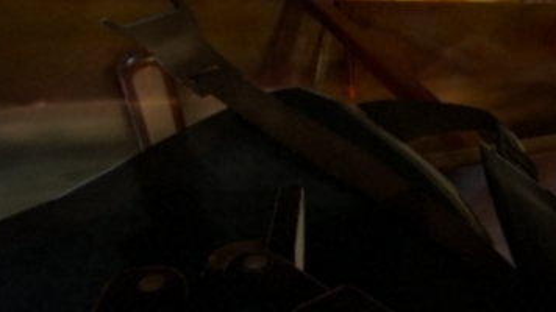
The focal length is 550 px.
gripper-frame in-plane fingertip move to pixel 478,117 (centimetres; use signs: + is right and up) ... 4, -2
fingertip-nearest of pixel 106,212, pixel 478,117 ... pixel 106,212
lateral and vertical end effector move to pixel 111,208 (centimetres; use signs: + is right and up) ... -11, -2
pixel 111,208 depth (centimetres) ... 20
